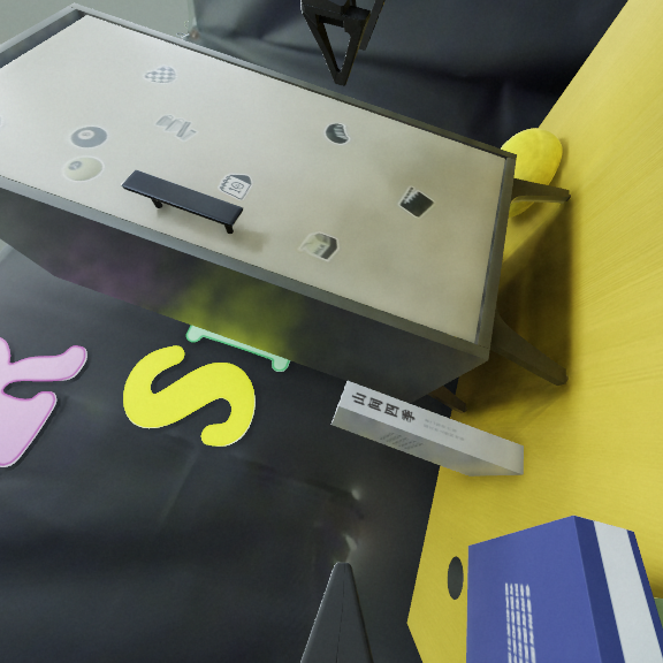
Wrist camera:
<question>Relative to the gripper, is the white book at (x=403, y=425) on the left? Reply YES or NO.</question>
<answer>NO</answer>
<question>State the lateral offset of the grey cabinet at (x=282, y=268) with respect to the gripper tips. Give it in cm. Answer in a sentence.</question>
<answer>For the fingers to line up with the grey cabinet at (x=282, y=268), the hand should shift 8.4 cm to the left.</answer>
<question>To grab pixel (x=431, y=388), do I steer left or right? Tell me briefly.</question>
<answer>To reach pixel (x=431, y=388), the hand has to go right.</answer>
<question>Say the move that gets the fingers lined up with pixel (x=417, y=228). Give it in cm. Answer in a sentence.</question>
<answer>In the plane at right angles to the fingers, the tool must move to align with pixel (x=417, y=228) by 9.1 cm to the right and 13.5 cm up.</answer>
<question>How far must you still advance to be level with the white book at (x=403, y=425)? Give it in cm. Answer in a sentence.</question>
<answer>The approach-axis offset between the TCP and the white book at (x=403, y=425) is 27.9 cm.</answer>
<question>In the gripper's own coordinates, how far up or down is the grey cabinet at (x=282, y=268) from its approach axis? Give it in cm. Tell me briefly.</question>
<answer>You'd move 8.2 cm up.</answer>
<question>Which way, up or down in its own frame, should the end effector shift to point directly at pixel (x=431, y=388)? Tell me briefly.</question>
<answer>Go down.</answer>
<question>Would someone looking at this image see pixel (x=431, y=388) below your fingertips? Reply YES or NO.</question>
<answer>NO.</answer>
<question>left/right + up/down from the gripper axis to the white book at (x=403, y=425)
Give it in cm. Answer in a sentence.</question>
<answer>It's 6.9 cm to the right and 12.2 cm down in the gripper's frame.</answer>
